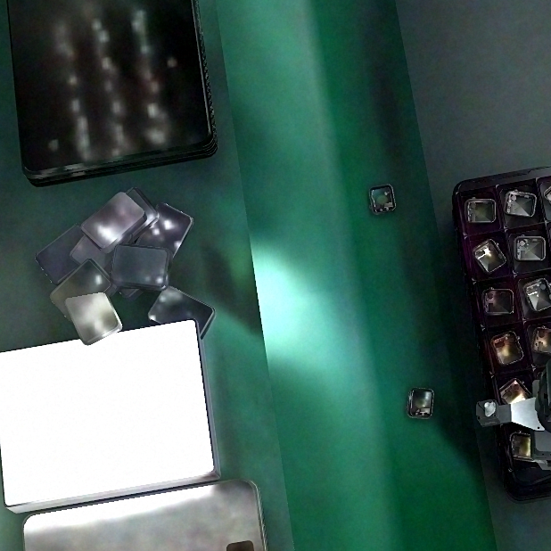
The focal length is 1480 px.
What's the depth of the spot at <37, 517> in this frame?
Approx. 7.0 feet.
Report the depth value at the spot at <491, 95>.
Approx. 7.6 feet.
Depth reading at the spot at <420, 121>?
Approx. 7.6 feet.
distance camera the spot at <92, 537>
Approx. 7.0 feet.
